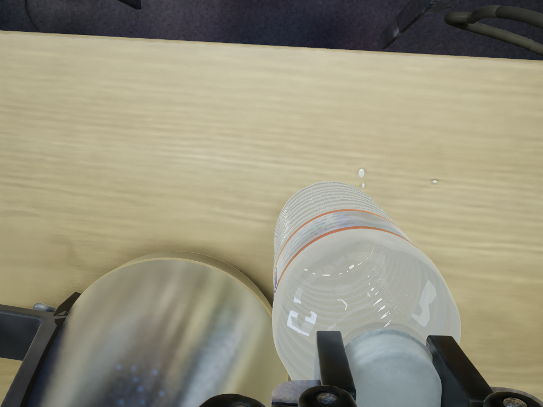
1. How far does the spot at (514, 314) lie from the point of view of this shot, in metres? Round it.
About 0.37m.
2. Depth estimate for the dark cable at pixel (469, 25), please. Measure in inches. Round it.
Its depth is about 18in.
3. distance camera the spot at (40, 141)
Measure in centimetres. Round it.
36cm or so.
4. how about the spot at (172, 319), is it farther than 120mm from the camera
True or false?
true
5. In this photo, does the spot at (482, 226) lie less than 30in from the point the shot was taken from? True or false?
true
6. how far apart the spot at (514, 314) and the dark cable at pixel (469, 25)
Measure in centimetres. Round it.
Roughly 23cm.
